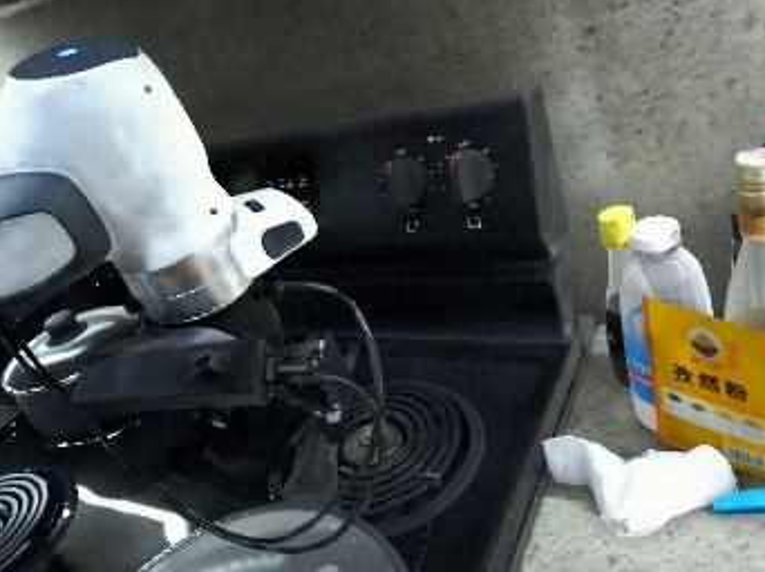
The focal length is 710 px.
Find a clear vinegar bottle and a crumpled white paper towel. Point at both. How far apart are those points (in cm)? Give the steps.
Clear vinegar bottle: pixel (658, 242), depth ≈ 62.7 cm
Crumpled white paper towel: pixel (649, 477), depth ≈ 61.4 cm
Gap across the image ≈ 20.5 cm
Depth gap = 62.7 − 61.4 = 1.3 cm
Straight-line distance = √(gap across the image² + depth gap²) = √(20.5² + 1.3²) = 20.5 cm
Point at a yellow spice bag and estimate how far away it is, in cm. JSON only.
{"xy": [737, 392], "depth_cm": 59.6}
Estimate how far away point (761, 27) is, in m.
0.656
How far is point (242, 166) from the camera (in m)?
0.893
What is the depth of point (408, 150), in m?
0.762
